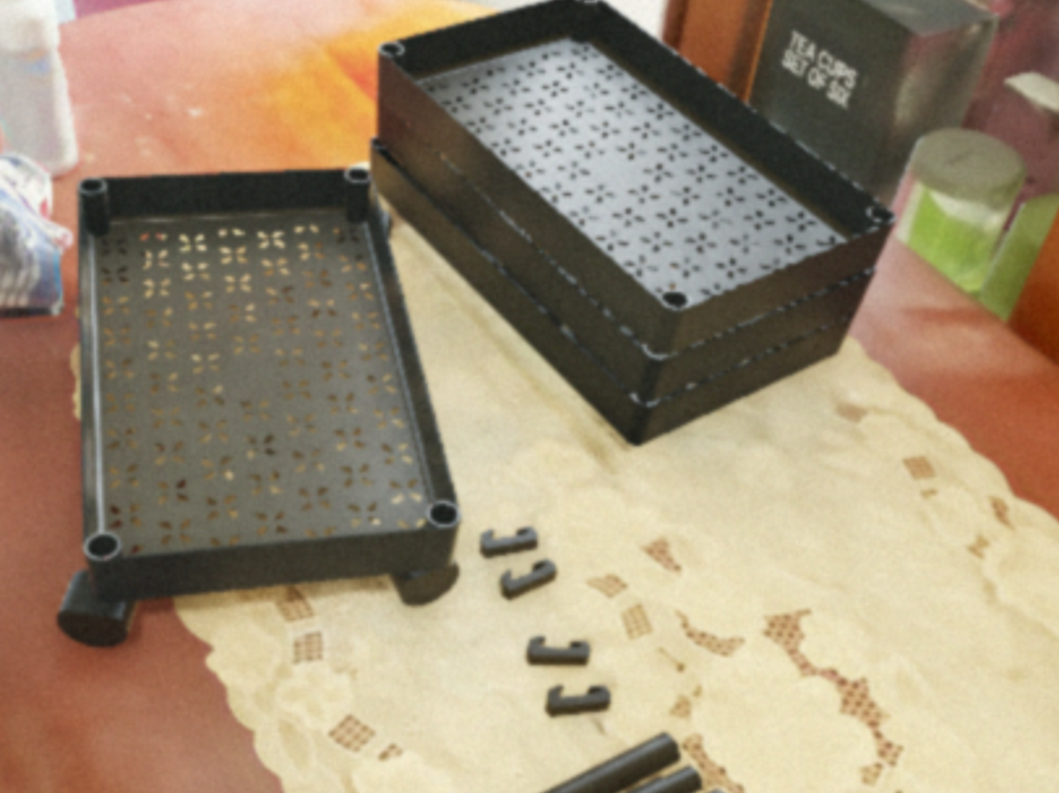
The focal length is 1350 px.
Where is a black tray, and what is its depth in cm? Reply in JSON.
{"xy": [123, 215], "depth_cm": 88.0}
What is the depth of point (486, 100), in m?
0.942
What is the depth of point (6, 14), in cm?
86.3
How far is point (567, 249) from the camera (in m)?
0.812
